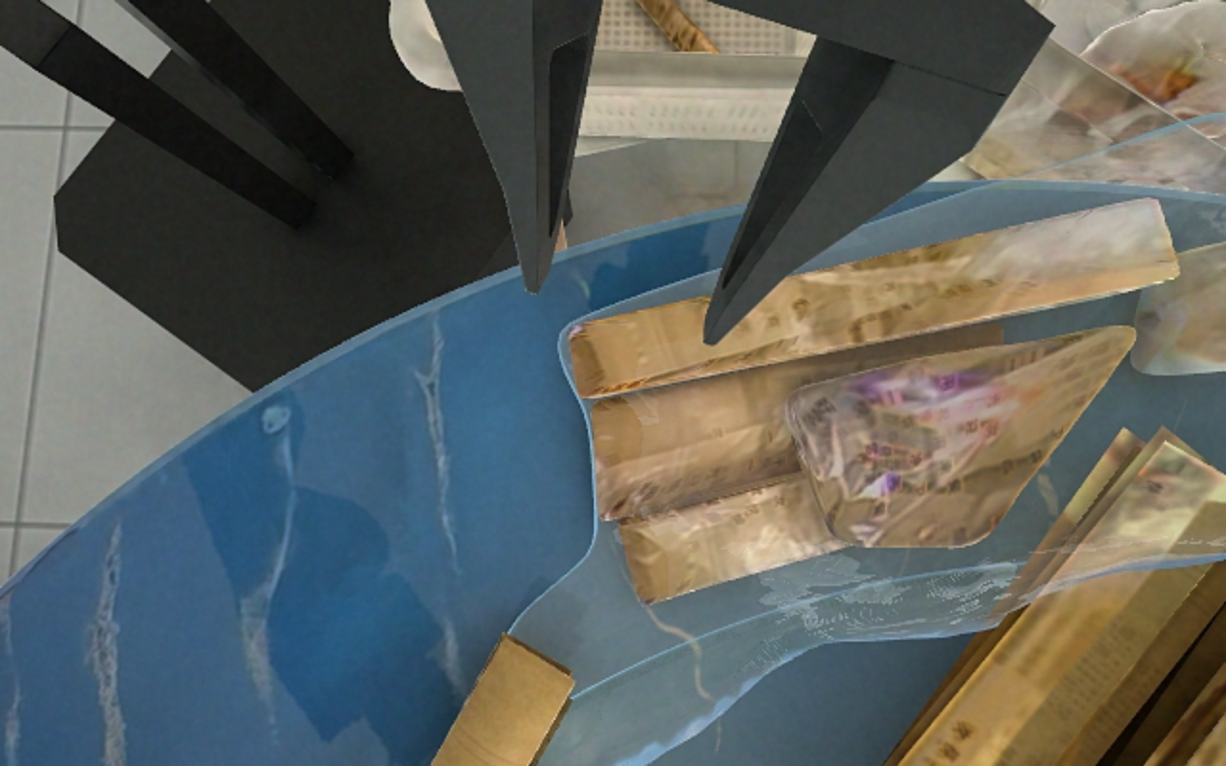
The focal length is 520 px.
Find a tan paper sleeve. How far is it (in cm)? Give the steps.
Location: (650, 558)
Edge pixels: (635, 517), (658, 601)
Size in the image = sqrt((658 - 635)^2 + (601 - 517)^2) = 87 px
Physical size: about 3.6 cm
Depth = focal length * physical size / size in the image = 520 * 3.6 / 87 = 21.5 cm
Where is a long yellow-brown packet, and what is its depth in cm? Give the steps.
Location: (508, 699)
Edge pixels: (467, 700), (540, 742)
Size in the image = sqrt((540 - 467)^2 + (742 - 700)^2) = 84 px
Physical size: about 3.3 cm
Depth = focal length * physical size / size in the image = 520 * 3.3 / 84 = 20.4 cm
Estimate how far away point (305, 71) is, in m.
0.804
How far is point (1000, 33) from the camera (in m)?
0.074
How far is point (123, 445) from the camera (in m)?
1.013
